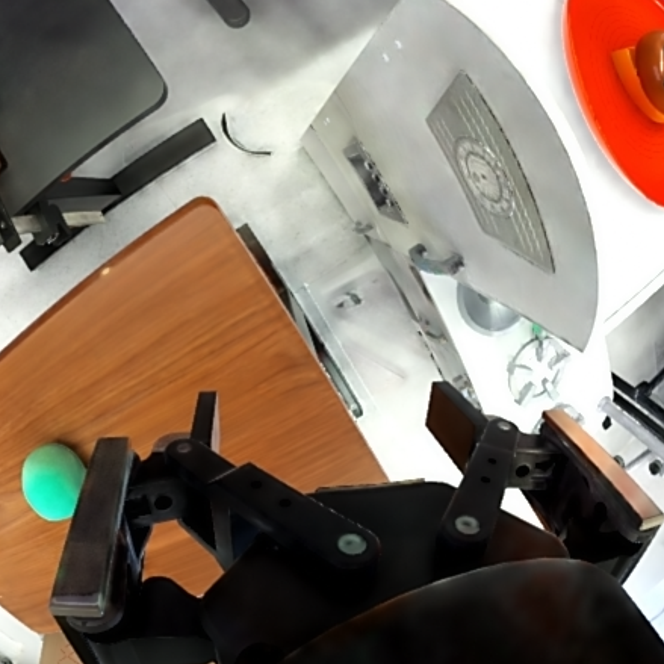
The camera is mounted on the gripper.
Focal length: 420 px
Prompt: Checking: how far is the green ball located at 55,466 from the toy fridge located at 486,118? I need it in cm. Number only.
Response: 39.7

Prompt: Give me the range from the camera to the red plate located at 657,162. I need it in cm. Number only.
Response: 22.7

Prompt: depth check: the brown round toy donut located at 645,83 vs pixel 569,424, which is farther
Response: brown round toy donut located at 645,83

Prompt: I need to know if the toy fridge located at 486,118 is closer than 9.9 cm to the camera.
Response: no

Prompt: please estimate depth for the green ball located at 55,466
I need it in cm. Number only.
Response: 27.3

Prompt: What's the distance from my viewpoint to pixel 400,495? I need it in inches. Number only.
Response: 3.8

